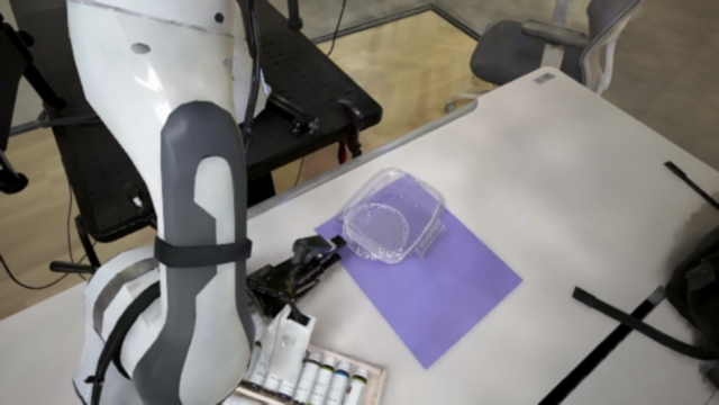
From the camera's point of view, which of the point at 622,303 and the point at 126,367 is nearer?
the point at 126,367

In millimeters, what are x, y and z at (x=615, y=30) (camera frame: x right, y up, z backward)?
(944, 633, -1380)

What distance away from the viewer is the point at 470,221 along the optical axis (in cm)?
78.4

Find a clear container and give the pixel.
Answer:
[426, 210]

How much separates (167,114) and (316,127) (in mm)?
640

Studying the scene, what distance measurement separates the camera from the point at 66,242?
150.4cm

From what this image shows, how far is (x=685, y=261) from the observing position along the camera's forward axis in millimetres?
710

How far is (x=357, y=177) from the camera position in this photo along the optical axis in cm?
83.9

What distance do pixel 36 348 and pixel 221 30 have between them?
0.64 metres

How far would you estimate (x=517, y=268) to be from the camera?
2.374ft

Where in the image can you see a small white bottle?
[355,394]

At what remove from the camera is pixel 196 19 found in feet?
0.83

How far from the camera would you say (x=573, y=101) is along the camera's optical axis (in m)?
1.04

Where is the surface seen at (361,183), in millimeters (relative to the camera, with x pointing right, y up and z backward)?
(4, 41, -828)

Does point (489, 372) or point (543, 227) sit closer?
point (489, 372)

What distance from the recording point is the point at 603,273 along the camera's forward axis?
72.5cm

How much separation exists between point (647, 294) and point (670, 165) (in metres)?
0.38

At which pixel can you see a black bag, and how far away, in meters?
(698,273), 0.627 meters

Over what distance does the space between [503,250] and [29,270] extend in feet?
5.57

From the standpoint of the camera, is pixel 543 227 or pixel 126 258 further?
pixel 543 227
